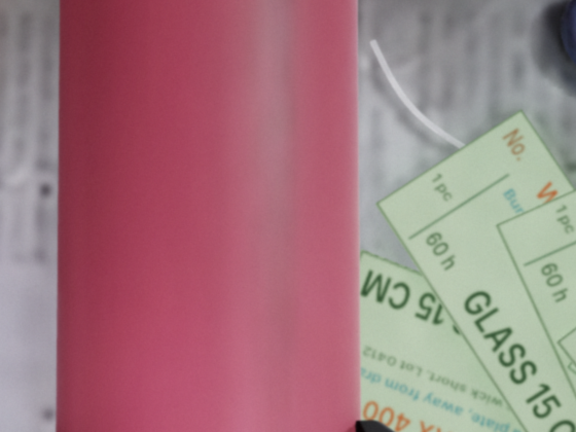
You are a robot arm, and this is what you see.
How much distance separates the camera from the green labels near (544,279)? Answer in a sentence.
Answer: The distance from the camera to the green labels near (544,279) comes out to 18.2 cm.
Taking depth into account, what's the distance between the spot at (63,133) and the green labels near (544,279)? Answer in a sentence.
Answer: The distance of the spot at (63,133) from the green labels near (544,279) is about 12.1 cm.
Looking at this photo, what's the depth of the spot at (476,301)? Answer in a sentence.
Answer: Seen from the camera, the spot at (476,301) lies at a depth of 18.2 cm.
Where along the depth axis is the spot at (487,373), counting from the camera? Answer in a sentence.
Answer: The range from the camera to the spot at (487,373) is 18.2 cm.
Which of the spot at (126,403) and the spot at (570,294) is at the front, depth-wise? Answer in a sentence.
Answer: In this photo, of the spot at (126,403) and the spot at (570,294), the one closer to the camera is the spot at (126,403).
Distance from the spot at (126,403) to the spot at (118,365)? Answer in a sentence.
Answer: The spot at (118,365) and the spot at (126,403) sit about 0.4 cm from each other.
What's farther from the viewpoint: the spot at (414,365) or the spot at (118,365)? Answer in a sentence.
Answer: Of the spot at (414,365) and the spot at (118,365), the one farther from the camera is the spot at (414,365).
Please report the distance between the lens and the spot at (63,133). Answer in a sentence.
Answer: The camera is separated from the spot at (63,133) by 9.2 cm.
